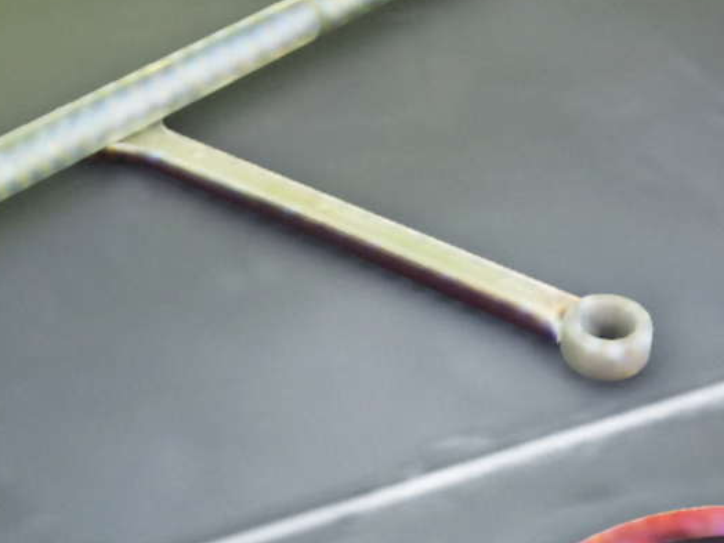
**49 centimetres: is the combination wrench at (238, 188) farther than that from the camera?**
Nope.

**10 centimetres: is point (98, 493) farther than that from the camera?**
Yep.

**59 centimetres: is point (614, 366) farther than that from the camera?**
Nope.

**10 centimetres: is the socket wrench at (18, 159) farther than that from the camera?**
Yep.

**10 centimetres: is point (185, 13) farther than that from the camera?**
Yep.

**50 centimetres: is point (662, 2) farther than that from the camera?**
Nope.

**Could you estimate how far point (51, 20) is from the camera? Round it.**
About 34 centimetres from the camera.

